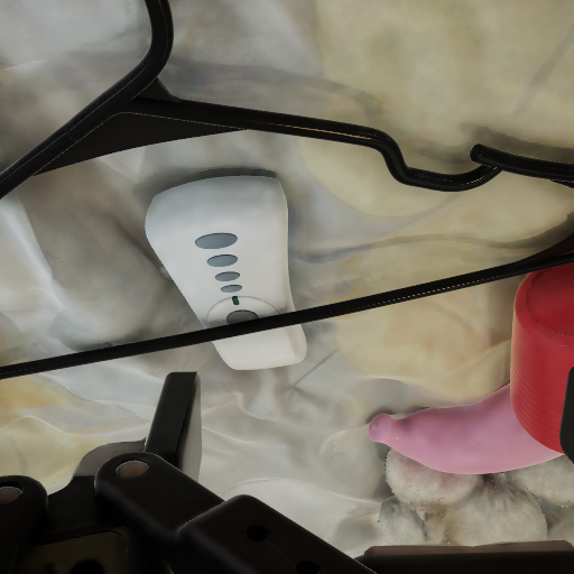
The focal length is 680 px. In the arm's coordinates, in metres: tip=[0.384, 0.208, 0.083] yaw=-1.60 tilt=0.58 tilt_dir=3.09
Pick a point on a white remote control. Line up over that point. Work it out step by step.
White remote control: at (213, 251)
Spot straight below the gripper: (342, 130)
Error right in the image ≈ -0.047 m
Error up in the image ≈ -0.068 m
Image right, in the arm's axes = (cos(yaw), sin(yaw)) = (cos(-1.60), sin(-1.60)) = (-0.029, -1.000)
Image up, in the arm's axes = (-sin(yaw), cos(yaw)) = (1.000, -0.029)
Move = error right × image right + error up × image up = -0.047 × (-0.029, -1.000) + (-0.068) × (1.000, -0.029) = (-0.067, 0.049) m
Goal = tip + move = (0.384, 0.208) + (-0.067, 0.049) = (0.317, 0.257) m
Distance to move = √((-0.067)² + 0.049²) = 0.083 m
Already lined up (within 0.02 m)? 0.083 ≥ 0.02, so no
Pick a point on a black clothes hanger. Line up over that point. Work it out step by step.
Black clothes hanger: at (150, 103)
Spot straight below the gripper: (342, 130)
Error right in the image ≈ -0.064 m
Error up in the image ≈ 0.012 m
Image right, in the arm's axes = (cos(yaw), sin(yaw)) = (cos(-1.60), sin(-1.60)) = (-0.029, -1.000)
Image up, in the arm's axes = (-sin(yaw), cos(yaw)) = (1.000, -0.029)
Move = error right × image right + error up × image up = -0.064 × (-0.029, -1.000) + 0.012 × (1.000, -0.029) = (0.014, 0.064) m
Goal = tip + move = (0.384, 0.208) + (0.014, 0.064) = (0.398, 0.272) m
Distance to move = √(0.014² + 0.064²) = 0.066 m
Already lined up (within 0.02 m)? 0.066 ≥ 0.02, so no
